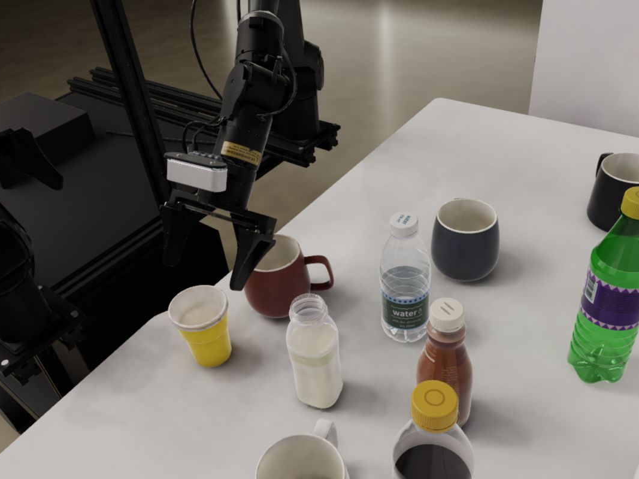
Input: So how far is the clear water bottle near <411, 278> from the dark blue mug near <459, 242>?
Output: About 134 mm.
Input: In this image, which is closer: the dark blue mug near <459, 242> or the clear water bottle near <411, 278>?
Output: The clear water bottle.
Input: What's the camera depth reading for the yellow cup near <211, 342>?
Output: About 710 mm.
